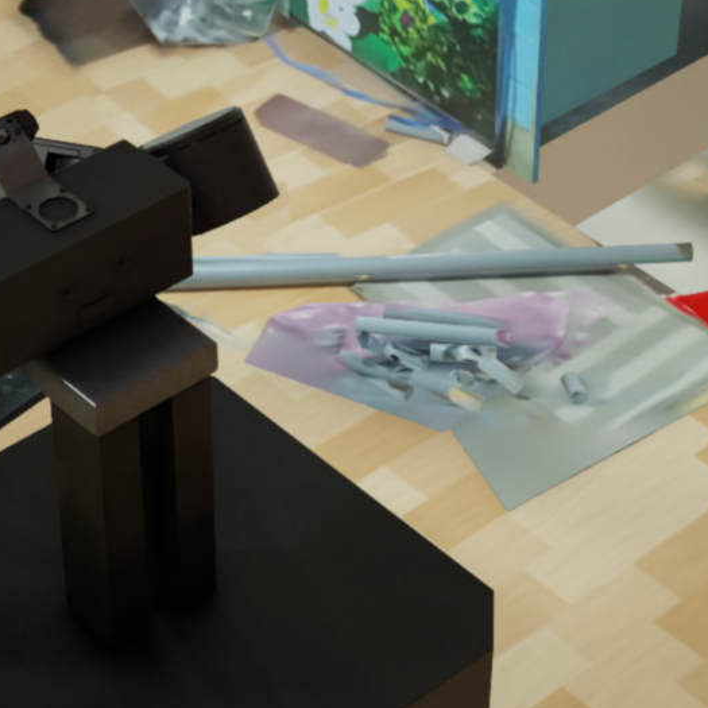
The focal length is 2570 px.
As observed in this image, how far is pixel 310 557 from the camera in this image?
287.0cm

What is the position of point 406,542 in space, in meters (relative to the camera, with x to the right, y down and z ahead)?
(0.059, 0.212, 2.890)

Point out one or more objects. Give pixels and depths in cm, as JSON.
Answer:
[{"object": "long grey pipe", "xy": [286, 267], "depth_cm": 362.7}, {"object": "flat mauve-brown strip", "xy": [316, 132], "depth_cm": 392.2}]

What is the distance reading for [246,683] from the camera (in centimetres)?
272.5

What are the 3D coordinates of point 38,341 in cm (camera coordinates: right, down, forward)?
(-31.5, -1.2, 256.1)

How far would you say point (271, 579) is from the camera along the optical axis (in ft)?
9.329

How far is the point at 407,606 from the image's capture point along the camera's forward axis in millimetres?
2815

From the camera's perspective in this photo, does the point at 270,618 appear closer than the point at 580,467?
Yes

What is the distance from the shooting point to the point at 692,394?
11.366 feet

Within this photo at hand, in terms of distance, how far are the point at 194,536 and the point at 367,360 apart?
731mm

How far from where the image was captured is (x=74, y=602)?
9.090 ft

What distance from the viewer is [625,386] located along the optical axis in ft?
11.402

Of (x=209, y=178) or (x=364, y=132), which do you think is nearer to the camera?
(x=209, y=178)

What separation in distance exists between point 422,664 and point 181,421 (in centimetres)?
38.2

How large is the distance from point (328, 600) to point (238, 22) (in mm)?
1492

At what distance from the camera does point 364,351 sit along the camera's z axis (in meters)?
3.495

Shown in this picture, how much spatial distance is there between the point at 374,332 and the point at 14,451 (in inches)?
25.75

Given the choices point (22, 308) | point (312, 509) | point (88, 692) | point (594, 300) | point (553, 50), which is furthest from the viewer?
point (553, 50)
